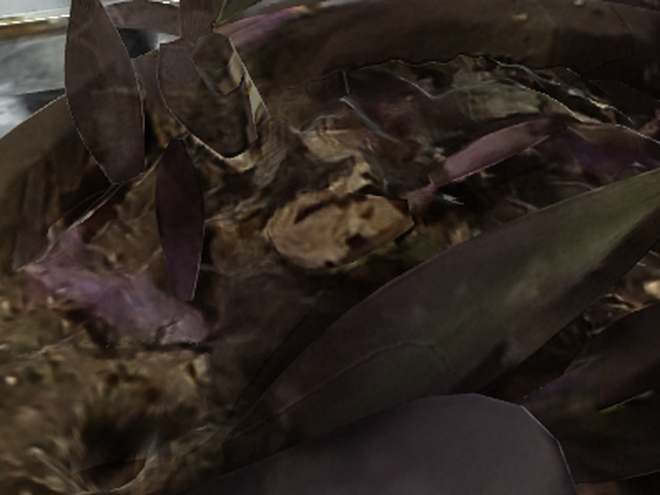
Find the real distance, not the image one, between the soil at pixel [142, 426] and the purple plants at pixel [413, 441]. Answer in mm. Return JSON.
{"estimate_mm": 91}
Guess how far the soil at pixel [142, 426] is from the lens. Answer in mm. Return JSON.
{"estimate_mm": 207}
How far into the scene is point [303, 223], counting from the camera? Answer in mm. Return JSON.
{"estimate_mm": 222}
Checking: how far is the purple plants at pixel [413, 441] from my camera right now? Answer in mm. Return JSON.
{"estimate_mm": 133}
